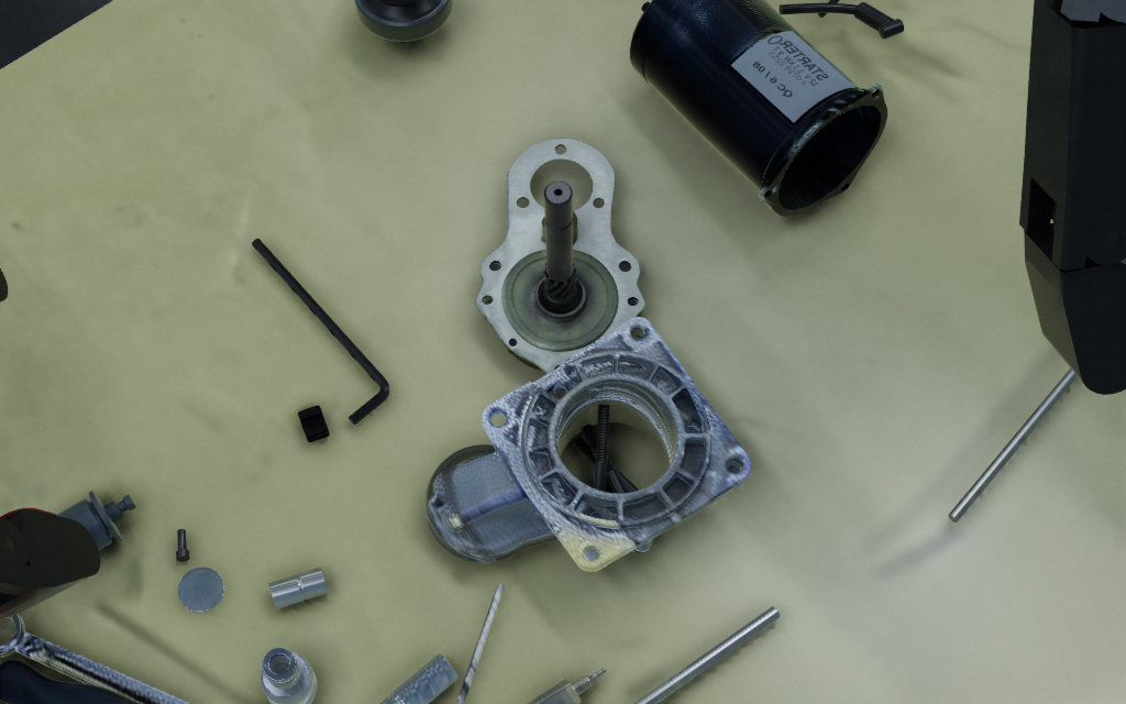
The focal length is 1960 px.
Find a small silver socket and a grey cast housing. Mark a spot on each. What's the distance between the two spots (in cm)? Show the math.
Small silver socket: pixel (286, 595), depth: about 86.0 cm
Grey cast housing: pixel (501, 497), depth: about 84.5 cm
Difference in the image plane: about 10.5 cm
Depth difference = 86.0 - 84.5 = 1.5 cm
Total distance = sqrt(difference in the image plane^2 + depth difference^2) = sqrt(10.5^2 + 1.5^2) = 10.6 cm
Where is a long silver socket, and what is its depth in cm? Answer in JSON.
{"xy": [440, 671], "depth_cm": 84.2}
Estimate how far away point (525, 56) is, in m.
0.991
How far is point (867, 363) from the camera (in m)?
0.918
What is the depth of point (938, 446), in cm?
90.0
